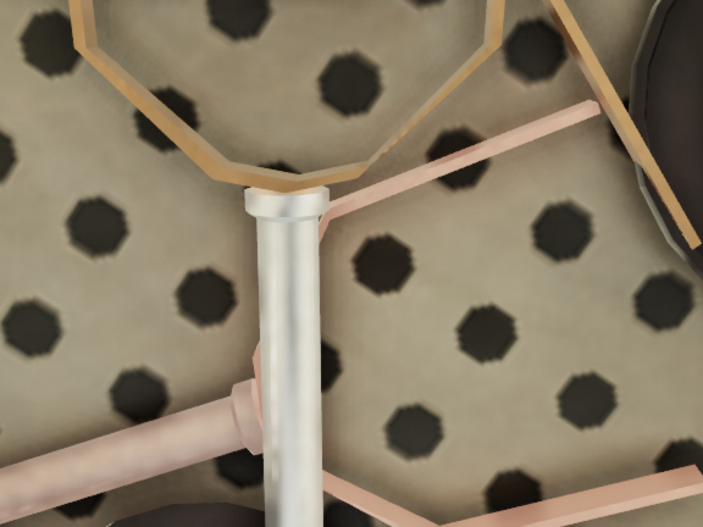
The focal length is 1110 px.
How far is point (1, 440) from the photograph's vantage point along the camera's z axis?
18.0 cm

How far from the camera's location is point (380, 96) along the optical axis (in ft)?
0.550

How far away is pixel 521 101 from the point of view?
0.551 feet

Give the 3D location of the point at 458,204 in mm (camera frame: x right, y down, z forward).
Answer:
(17, -9, 171)

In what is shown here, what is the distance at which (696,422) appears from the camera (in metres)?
0.179

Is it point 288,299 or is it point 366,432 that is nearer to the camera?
point 288,299

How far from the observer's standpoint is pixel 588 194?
0.171 metres

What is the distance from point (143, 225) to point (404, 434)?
54mm

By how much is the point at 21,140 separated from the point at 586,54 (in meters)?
0.085

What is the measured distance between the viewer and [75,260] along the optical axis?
17.4 cm

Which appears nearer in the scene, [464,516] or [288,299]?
[288,299]

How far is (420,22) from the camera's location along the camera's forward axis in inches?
6.50

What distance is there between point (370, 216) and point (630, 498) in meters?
0.060

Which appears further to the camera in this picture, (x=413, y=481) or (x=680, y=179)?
(x=413, y=481)

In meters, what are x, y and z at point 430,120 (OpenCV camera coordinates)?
(0.012, -0.022, 0.168)

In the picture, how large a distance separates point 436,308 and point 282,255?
0.031 metres

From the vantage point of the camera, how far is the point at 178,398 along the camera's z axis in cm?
17.9

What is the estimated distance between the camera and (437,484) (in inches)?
7.17

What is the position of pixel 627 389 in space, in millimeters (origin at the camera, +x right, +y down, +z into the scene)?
(44, 20, 178)

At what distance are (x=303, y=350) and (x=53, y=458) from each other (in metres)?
0.046
